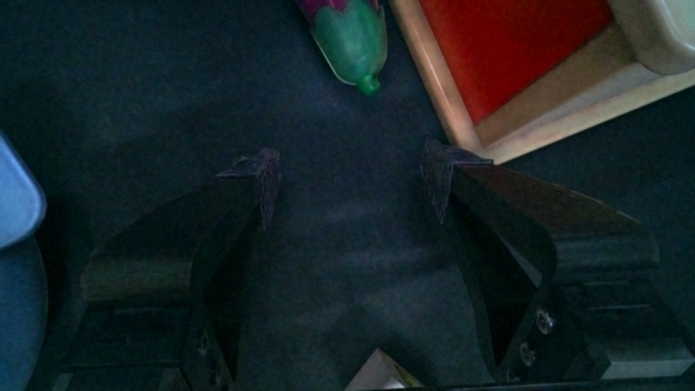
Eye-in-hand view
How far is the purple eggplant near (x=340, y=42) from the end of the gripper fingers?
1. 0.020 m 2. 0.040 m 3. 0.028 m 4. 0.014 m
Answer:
2
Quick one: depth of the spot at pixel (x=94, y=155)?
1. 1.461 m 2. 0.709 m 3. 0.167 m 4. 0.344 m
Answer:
3
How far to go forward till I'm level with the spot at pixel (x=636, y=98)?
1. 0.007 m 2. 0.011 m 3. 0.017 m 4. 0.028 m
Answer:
4
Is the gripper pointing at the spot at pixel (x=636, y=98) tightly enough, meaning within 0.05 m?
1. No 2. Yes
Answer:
1
